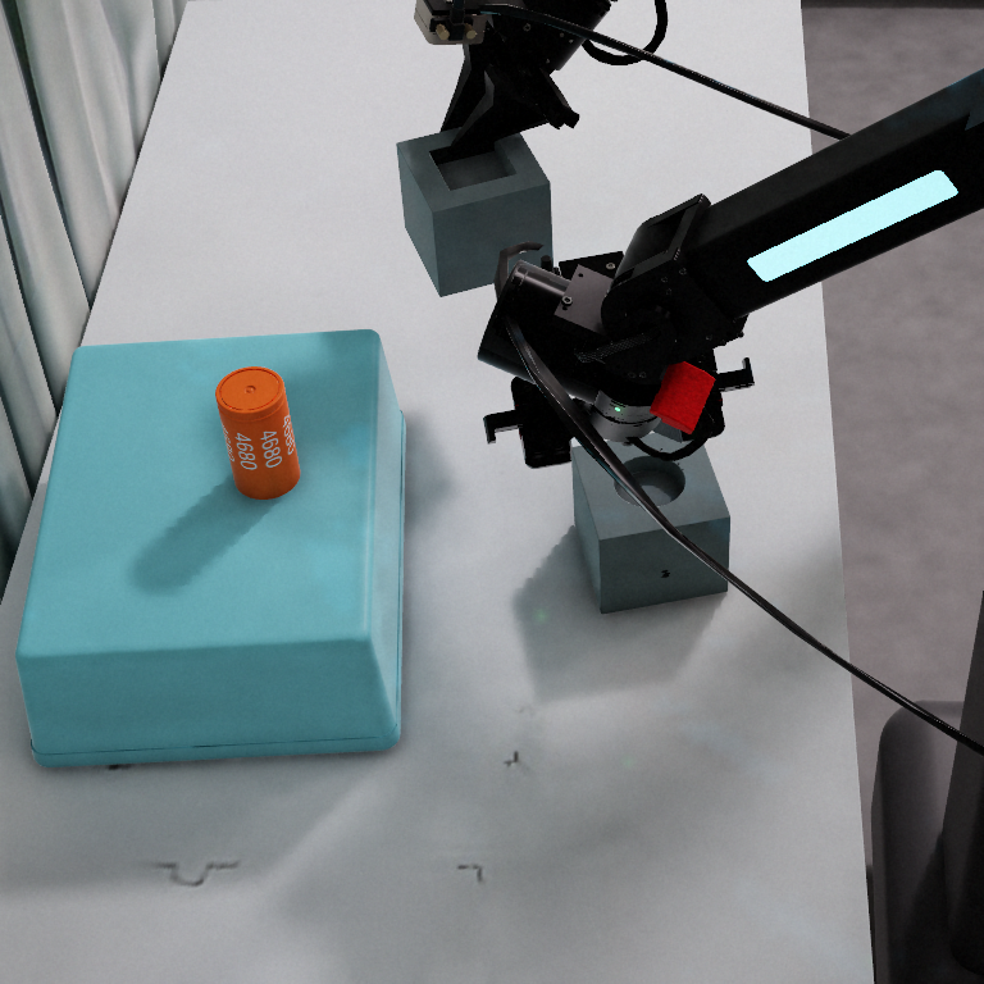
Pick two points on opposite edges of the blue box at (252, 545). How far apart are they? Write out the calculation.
Physical size ≈ 26.0 cm
Endpoints: (33, 557), (403, 538)
Size in the image = √((403 - 33)² + (557 - 538)²) = 370 px
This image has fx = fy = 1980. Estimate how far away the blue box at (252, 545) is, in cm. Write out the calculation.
Depth = focal length · physical size / size in the image = 1980 · 26.0 / 370 = 139.1 cm
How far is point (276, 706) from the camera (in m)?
1.308
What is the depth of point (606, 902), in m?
1.248
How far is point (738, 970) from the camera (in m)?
1.209
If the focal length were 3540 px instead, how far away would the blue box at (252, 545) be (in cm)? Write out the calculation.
Depth = focal length · physical size / size in the image = 3540 · 26.0 / 370 = 248.8 cm
